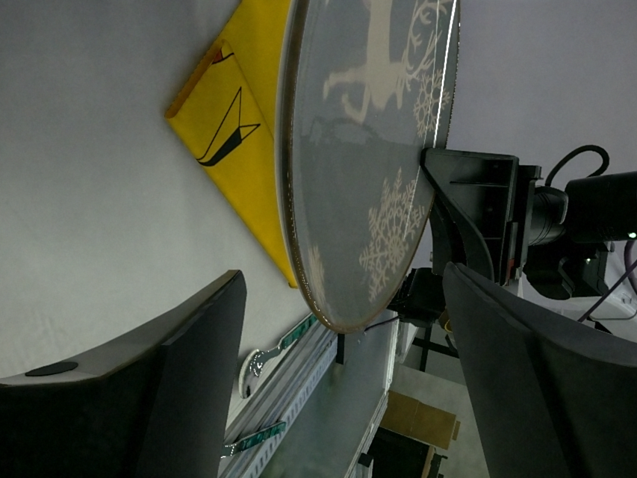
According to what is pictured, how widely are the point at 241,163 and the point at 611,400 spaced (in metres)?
0.331

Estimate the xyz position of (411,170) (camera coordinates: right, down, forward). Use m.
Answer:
(0.061, -0.045, 0.300)

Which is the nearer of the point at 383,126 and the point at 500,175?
the point at 383,126

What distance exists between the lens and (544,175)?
87.5cm

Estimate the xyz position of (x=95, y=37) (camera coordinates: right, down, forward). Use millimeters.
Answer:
(-114, -103, 242)

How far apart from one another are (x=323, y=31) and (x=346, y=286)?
11.8 centimetres

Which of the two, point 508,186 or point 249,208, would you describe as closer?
point 508,186

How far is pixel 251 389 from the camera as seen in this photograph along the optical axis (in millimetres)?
471

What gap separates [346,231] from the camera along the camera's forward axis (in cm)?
22.7

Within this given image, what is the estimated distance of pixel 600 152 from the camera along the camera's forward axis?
39.3 centimetres

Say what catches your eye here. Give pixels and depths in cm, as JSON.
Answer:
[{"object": "spoon", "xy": [250, 382], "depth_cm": 47.6}, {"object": "grey plate", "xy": [335, 160], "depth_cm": 20.0}, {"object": "fork", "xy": [281, 426], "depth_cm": 57.0}]

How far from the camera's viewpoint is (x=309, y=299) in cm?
17.3

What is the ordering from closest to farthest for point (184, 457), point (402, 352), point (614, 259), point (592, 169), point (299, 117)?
point (184, 457) < point (299, 117) < point (614, 259) < point (592, 169) < point (402, 352)

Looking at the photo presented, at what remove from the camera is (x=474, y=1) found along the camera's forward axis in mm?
801

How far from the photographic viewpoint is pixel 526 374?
8.6 cm

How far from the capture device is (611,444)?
0.204 feet

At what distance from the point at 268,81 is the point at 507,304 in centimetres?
33.3

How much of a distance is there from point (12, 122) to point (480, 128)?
2.724 feet
